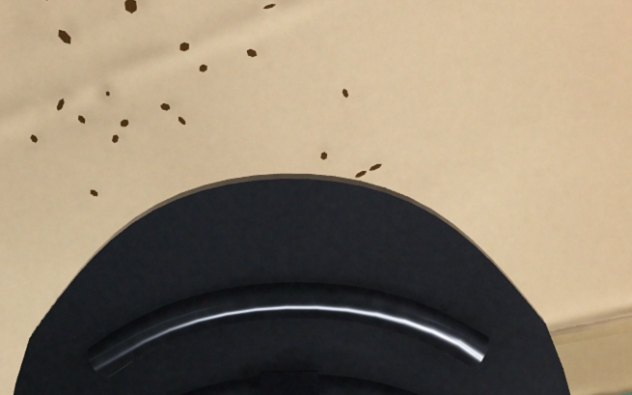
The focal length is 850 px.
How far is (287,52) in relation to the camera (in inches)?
7.25

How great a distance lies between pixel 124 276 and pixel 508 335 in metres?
0.05

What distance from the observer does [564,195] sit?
0.21 m

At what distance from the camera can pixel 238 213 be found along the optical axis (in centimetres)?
9.5

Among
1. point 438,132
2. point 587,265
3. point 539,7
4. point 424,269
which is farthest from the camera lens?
point 587,265

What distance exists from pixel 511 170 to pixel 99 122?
0.10 meters

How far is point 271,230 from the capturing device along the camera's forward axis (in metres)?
0.10

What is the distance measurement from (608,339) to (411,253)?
0.15 metres

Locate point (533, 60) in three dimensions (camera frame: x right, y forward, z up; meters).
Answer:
(0.047, 0.185, 0.030)

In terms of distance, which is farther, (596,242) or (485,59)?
(596,242)

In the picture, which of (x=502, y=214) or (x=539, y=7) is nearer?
(x=539, y=7)

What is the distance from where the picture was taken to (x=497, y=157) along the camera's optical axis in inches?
7.94

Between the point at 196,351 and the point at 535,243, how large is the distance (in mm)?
133

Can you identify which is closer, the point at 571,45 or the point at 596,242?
the point at 571,45

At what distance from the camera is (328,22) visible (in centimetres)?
17.9

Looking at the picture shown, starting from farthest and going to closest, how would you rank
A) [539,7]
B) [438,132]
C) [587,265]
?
[587,265], [438,132], [539,7]

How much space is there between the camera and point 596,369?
0.774ft

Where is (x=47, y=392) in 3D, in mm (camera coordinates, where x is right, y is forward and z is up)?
(-34, 105, -24)

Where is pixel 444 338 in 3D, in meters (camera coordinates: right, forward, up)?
(0.015, 0.101, -0.017)

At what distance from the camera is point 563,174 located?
0.670 feet

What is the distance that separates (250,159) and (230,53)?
30 mm

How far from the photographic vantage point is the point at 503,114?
19.4 cm
